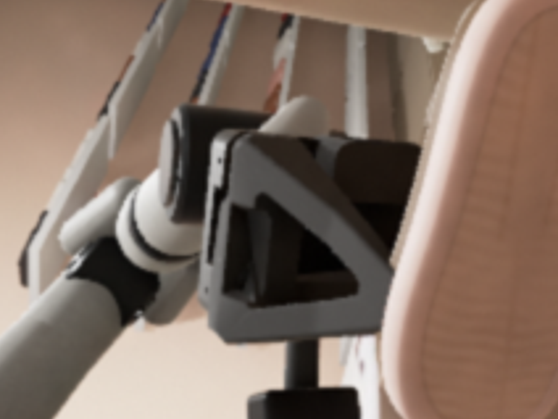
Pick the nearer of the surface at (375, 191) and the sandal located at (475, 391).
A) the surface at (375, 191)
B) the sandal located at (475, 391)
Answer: B)
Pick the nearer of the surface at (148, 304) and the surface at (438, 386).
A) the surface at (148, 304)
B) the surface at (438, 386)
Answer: B)
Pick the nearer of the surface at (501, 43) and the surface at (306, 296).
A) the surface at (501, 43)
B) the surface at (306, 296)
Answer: A)
